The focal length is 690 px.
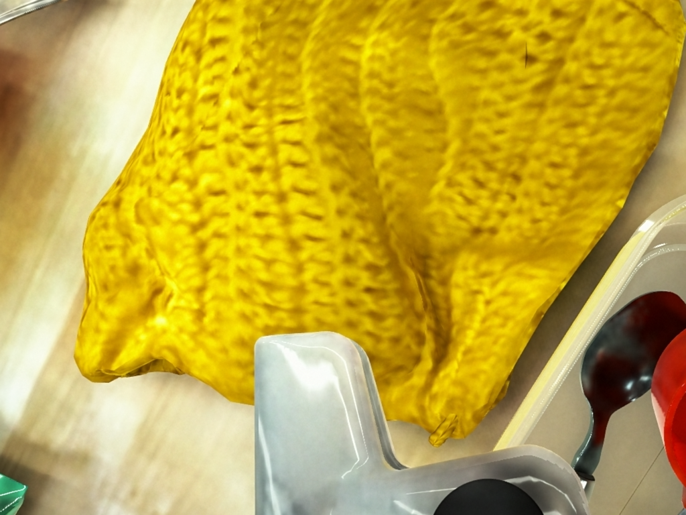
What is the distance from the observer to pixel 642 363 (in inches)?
9.80

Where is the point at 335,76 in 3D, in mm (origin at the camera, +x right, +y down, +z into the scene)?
(-2, -58, 220)

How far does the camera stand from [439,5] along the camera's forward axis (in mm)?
240

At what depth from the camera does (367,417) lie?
143 mm

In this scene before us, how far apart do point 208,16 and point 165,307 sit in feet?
0.305

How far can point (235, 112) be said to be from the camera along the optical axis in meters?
0.208

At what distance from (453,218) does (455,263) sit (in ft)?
0.055

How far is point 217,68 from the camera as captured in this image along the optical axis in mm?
212

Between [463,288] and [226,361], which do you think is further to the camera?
[463,288]

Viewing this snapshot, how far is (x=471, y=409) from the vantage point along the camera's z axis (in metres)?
0.232

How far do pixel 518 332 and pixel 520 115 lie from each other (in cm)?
7.5

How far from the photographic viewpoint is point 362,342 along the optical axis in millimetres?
223

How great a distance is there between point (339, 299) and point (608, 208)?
0.100 metres

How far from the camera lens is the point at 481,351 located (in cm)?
23.5

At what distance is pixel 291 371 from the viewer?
5.95 inches

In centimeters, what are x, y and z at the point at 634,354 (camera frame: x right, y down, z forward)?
(10.5, 3.5, 24.8)

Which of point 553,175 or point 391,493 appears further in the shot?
point 553,175

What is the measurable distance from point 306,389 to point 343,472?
1.9 cm

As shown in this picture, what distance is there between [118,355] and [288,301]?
0.063 meters

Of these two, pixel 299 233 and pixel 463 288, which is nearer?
pixel 299 233

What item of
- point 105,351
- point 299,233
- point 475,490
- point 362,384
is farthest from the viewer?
point 105,351

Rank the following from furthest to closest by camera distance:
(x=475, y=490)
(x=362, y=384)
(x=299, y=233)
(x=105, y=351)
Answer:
1. (x=105, y=351)
2. (x=299, y=233)
3. (x=362, y=384)
4. (x=475, y=490)

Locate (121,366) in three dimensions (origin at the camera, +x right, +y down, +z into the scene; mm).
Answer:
(-73, 36, 227)
